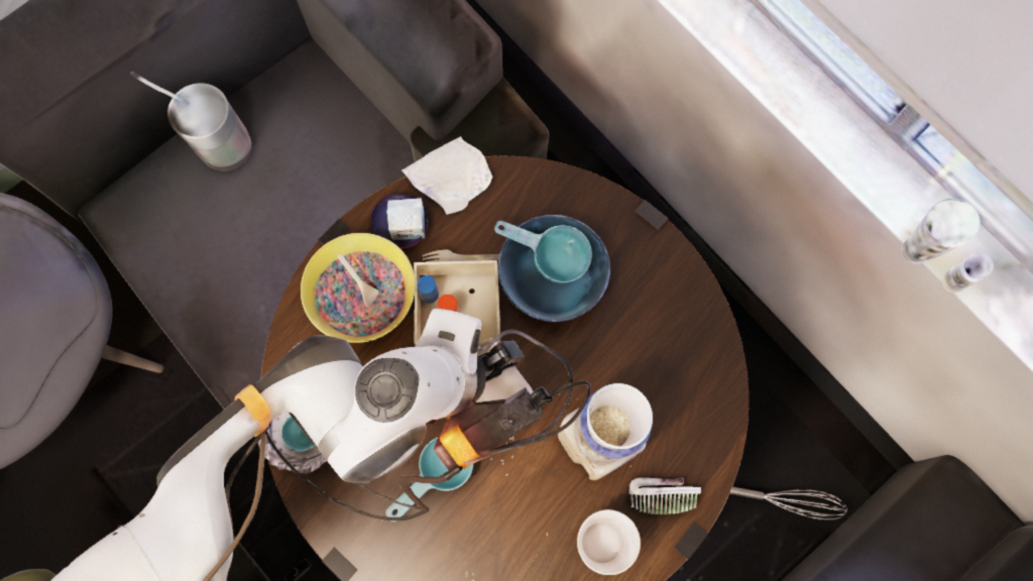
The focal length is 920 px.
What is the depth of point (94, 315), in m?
2.146
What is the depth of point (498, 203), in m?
1.537
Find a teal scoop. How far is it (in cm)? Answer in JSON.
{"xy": [559, 261], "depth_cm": 150.2}
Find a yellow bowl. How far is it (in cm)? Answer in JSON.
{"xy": [349, 246], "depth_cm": 146.8}
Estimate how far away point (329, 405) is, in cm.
103.3
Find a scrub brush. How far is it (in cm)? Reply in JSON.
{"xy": [642, 482], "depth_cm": 139.8}
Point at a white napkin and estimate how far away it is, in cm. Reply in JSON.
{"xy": [463, 161], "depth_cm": 155.1}
